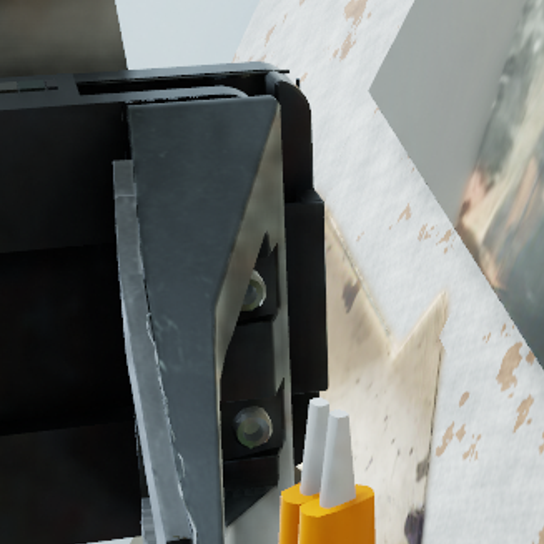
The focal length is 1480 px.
Who is nearer to the camera, the point at <313, 446> or the point at <62, 383>? Reply in plain English. Answer: Checking the point at <313, 446> against the point at <62, 383>, the one with less depth is the point at <313, 446>.
Can you tell how far the point at <183, 180> is from the camera? Round it. Reply in plain English. Answer: Relative to the camera, the point at <183, 180> sits at a depth of 19 centimetres.
the depth at the point at <62, 152>? Round it. Reply in plain English. Answer: The distance from the camera to the point at <62, 152> is 21 centimetres.
What's the range from the camera to the point at <267, 90>? Round it. Reply in plain English. Answer: The camera depth at the point at <267, 90> is 23 centimetres.
Camera-to-point at <403, 67> range? Round it. Reply in plain English. Answer: Looking through the camera, the point at <403, 67> is about 73 centimetres away.
Give the depth of the point at <142, 383> relative to the camera. Round it. Reply in plain English. Answer: From where the picture was taken, the point at <142, 383> is about 16 centimetres away.
